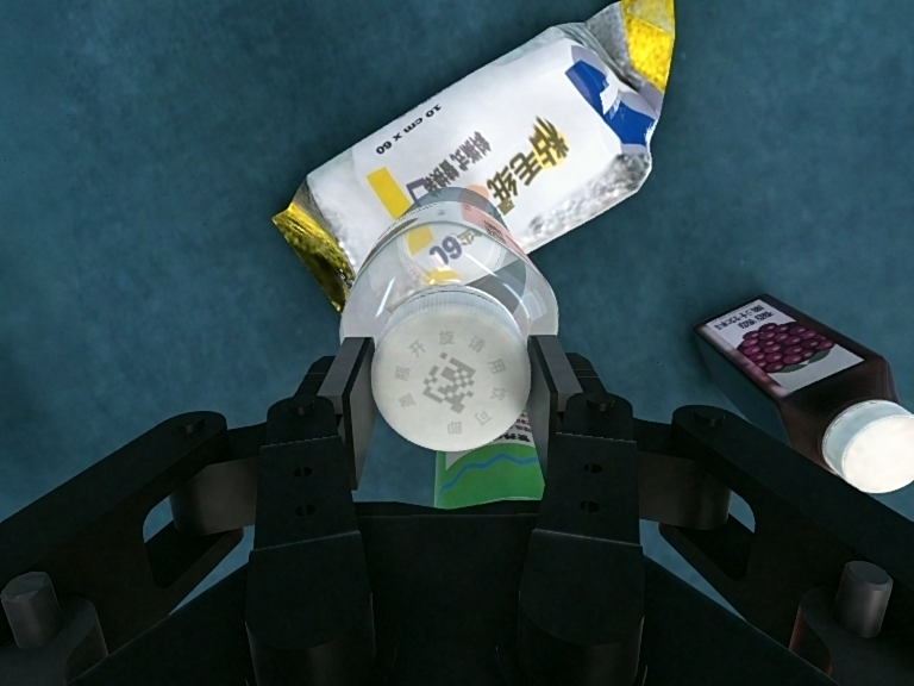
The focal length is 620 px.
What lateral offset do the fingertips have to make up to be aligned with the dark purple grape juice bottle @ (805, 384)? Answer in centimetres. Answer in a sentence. The lateral shift required before the jaws line up with the dark purple grape juice bottle @ (805, 384) is 17.3 cm right.
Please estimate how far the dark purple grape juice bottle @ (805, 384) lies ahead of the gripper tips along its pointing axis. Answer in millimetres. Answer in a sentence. Measured along the approach axis, the fingertips are short of the dark purple grape juice bottle @ (805, 384) by 134 mm.
